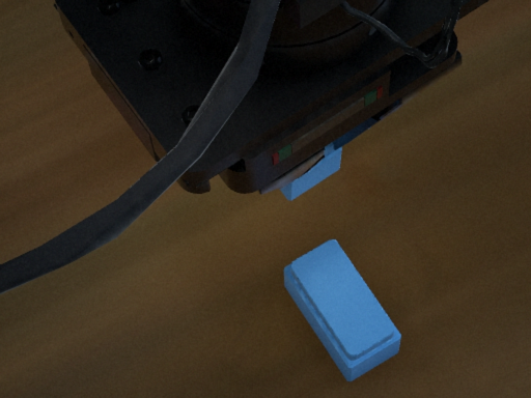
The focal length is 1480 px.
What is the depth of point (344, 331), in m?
0.465
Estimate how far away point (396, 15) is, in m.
0.363
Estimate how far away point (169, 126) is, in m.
0.353
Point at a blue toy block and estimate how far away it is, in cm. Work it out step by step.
Location: (328, 266)
Edges: (304, 254), (378, 364)
Size in the image = √((378 - 304)² + (364 - 254)²) = 133 px
Physical size ≈ 4.3 cm
Depth = focal length × physical size / size in the image = 1480 × 4.3 / 133 = 47.8 cm
